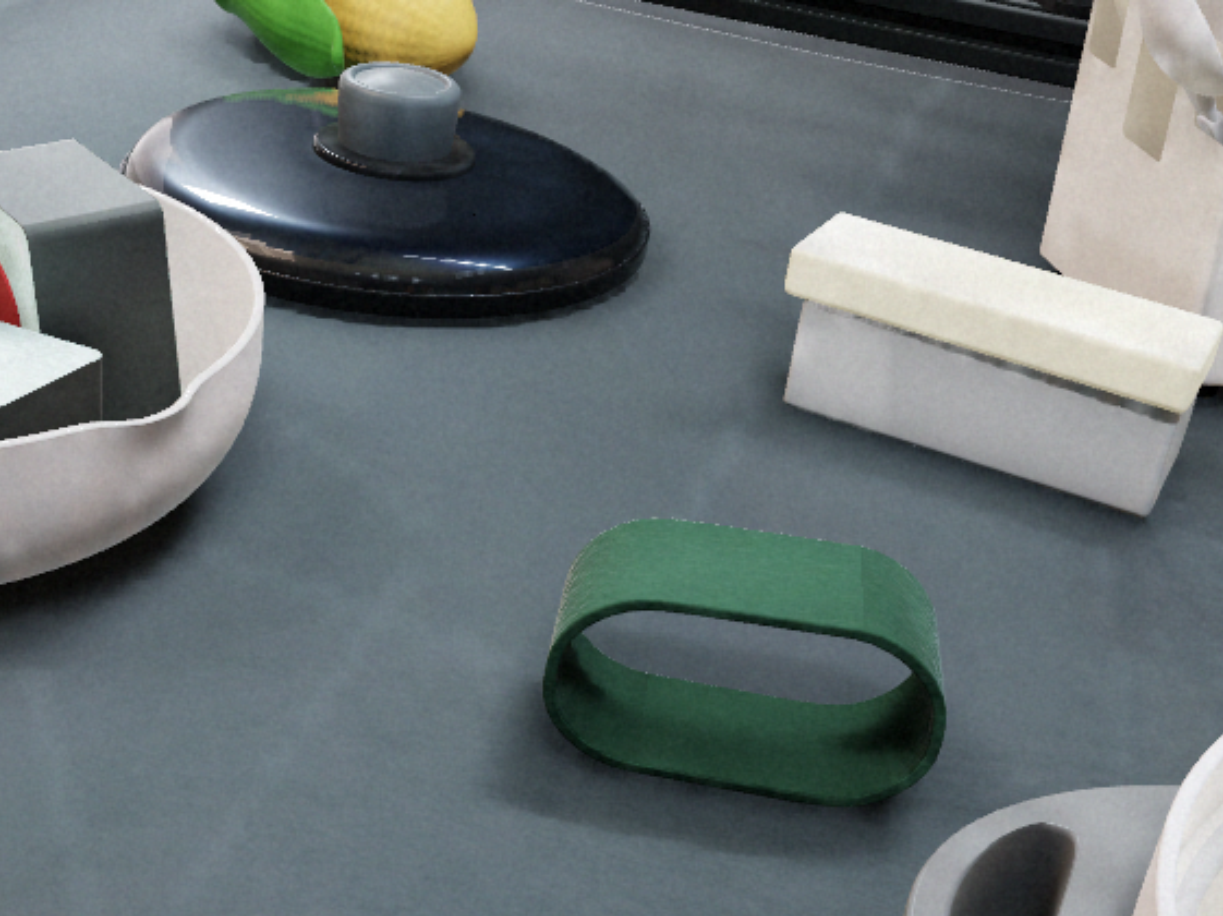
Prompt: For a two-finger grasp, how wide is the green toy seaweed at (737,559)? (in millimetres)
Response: around 34 mm

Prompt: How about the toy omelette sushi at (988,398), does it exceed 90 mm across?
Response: no

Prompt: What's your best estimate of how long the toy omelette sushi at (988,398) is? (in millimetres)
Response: around 70 mm

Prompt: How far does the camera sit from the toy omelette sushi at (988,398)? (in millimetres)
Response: around 335 mm

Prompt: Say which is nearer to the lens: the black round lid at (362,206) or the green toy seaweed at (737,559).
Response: the green toy seaweed

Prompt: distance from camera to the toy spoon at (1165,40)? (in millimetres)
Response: around 346 mm

